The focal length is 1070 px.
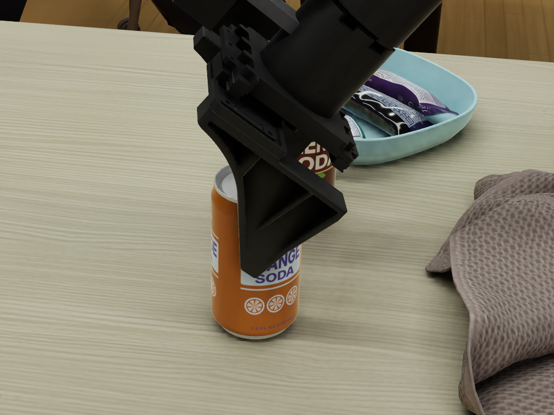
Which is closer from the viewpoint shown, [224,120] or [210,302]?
[224,120]

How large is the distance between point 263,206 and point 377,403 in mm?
138

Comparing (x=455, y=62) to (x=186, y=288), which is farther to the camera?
(x=455, y=62)

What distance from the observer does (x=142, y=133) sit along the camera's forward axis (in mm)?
931

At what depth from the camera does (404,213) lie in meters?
0.83

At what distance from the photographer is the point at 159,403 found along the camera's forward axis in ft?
2.09

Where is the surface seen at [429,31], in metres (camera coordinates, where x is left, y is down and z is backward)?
(-0.339, -0.392, -2.393)

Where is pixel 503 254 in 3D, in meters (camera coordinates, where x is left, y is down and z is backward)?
(-0.149, 0.031, -0.706)

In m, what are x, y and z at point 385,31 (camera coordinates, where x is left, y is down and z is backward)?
(-0.059, -0.096, -0.587)

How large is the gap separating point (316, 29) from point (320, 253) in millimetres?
230

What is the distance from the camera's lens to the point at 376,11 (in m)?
0.58

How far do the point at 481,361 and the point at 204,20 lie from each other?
256 mm

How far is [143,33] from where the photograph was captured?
3.686ft

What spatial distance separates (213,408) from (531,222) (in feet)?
0.83

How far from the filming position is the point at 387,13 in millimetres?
580

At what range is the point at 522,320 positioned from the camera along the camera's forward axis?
2.126ft

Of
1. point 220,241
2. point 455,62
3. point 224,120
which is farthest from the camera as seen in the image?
point 455,62

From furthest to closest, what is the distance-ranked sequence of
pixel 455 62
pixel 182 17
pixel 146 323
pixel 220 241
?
pixel 182 17 → pixel 455 62 → pixel 146 323 → pixel 220 241

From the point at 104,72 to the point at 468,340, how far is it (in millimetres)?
542

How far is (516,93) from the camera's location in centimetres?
102.5

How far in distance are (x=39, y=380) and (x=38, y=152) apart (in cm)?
29.3

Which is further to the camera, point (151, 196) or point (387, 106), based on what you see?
point (387, 106)

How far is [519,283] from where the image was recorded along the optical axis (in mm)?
682
